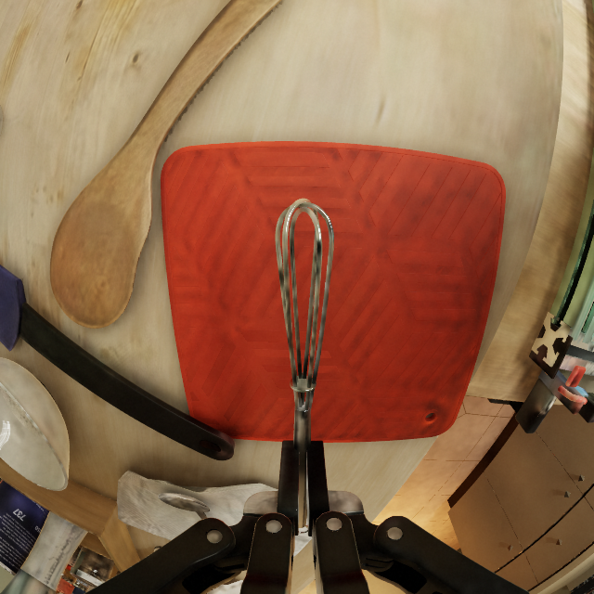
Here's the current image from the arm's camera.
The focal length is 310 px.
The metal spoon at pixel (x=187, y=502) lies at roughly 230 mm from the camera.
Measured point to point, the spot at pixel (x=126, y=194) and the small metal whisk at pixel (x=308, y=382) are 130 mm apart.
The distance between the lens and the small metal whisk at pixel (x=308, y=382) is 100 mm.
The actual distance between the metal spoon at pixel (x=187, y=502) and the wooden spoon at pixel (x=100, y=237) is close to 242 mm.
